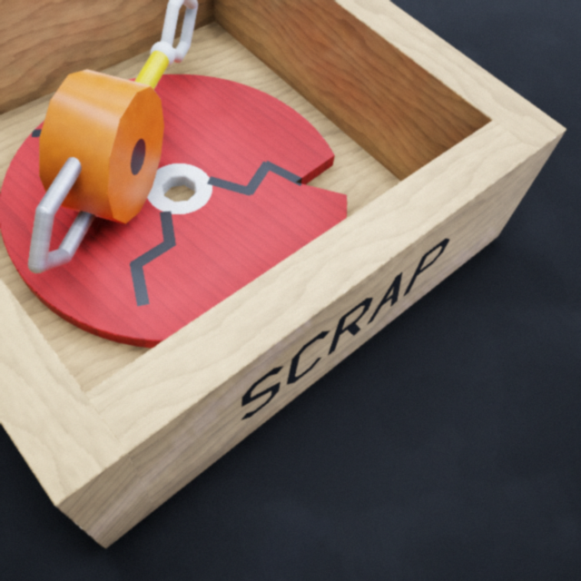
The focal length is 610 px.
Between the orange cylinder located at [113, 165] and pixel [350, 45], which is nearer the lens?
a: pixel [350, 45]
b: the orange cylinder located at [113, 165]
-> b
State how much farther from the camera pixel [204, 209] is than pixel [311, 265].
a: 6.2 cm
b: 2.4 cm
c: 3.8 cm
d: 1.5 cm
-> a
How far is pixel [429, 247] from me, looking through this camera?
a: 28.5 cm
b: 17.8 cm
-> b
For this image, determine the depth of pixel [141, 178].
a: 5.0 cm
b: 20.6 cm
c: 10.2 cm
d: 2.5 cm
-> b
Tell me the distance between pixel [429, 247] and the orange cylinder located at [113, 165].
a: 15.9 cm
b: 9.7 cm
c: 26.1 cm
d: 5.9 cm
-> b
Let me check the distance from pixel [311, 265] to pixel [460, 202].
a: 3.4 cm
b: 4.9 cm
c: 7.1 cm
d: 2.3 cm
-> b
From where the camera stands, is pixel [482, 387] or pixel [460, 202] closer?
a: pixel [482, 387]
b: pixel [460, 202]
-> b
